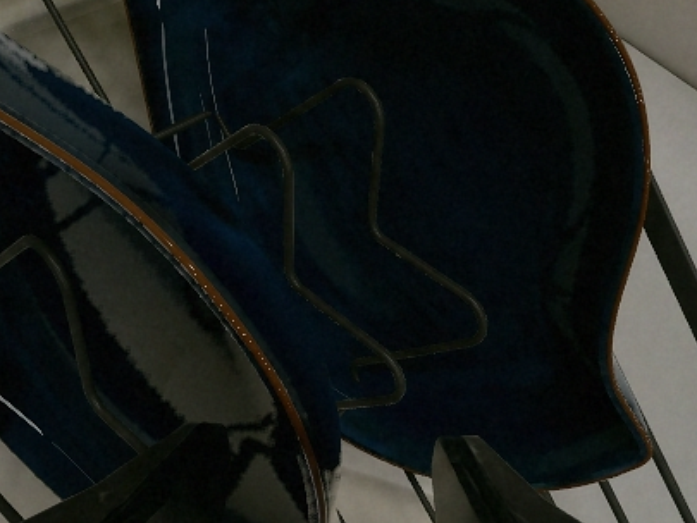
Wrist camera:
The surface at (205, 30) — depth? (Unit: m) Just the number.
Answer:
0.236
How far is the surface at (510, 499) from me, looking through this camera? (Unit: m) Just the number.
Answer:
0.107
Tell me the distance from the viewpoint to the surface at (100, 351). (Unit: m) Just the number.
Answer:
0.213
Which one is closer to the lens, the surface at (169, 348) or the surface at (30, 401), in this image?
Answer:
surface at (169, 348)
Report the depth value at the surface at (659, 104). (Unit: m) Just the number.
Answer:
0.417
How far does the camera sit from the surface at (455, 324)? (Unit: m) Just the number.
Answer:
0.238
